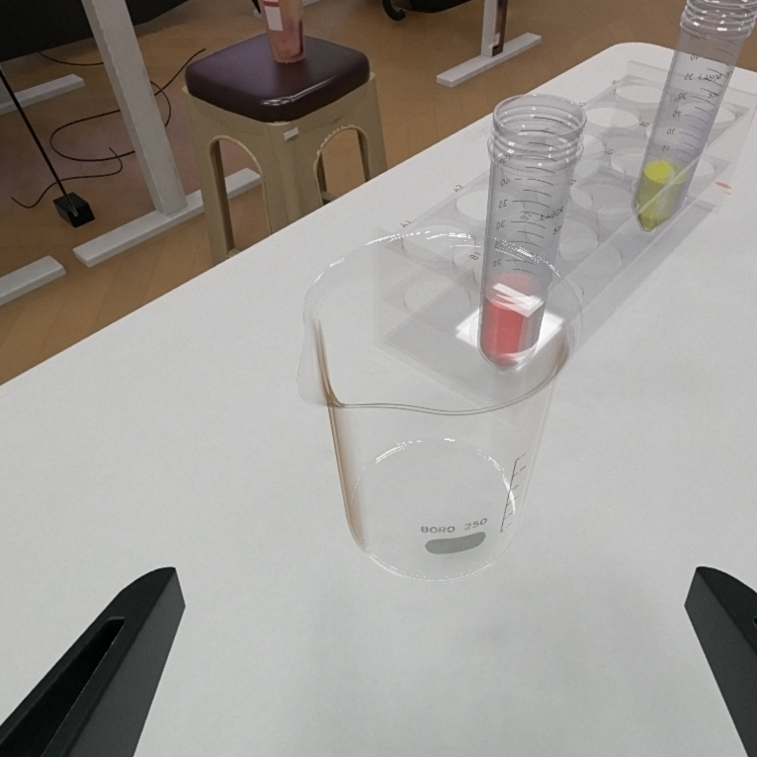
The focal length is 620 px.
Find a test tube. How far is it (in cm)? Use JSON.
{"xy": [714, 45], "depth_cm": 27.2}
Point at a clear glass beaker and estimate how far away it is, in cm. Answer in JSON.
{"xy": [462, 373], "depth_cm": 23.5}
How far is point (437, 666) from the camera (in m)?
0.211
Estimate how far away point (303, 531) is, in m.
0.244
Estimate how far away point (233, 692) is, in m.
0.206
